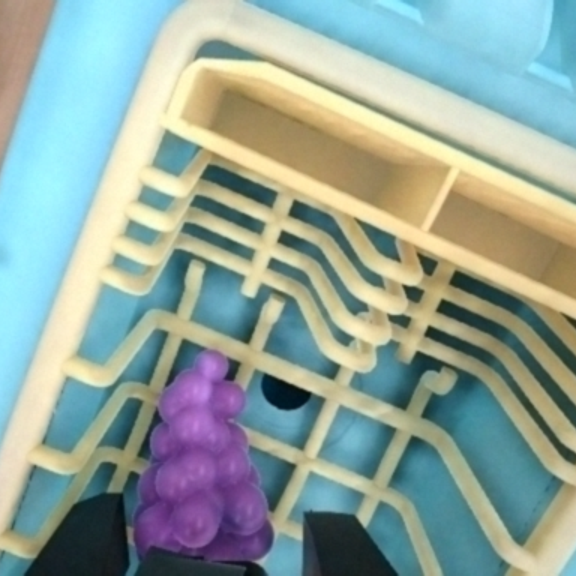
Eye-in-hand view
Operator: Homework: in the wrist camera image, how far above or below the gripper axis is the yellow dish rack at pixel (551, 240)? Measure in inches.
Robot: Looks like 3.2 in up.
Operator: For alignment with the spot at pixel (342, 296), how should the TCP move sideways and vertically in the tool frame? Measure in inches.
Robot: 1.6 in to the right and 2.4 in up should do it.
Operator: How far across, left or right, is the yellow dish rack from the jaws? Measure in inches.
Robot: Just about 3.6 in to the right.
Operator: What is the distance between the camera and the yellow dish rack? Measure in inches.
Robot: Close to 6.2 in.
Operator: Compute the lateral displacement of the spot at pixel (300, 216) from the center of the fingertips. Measure in inches.
Robot: Around 1.0 in to the right.
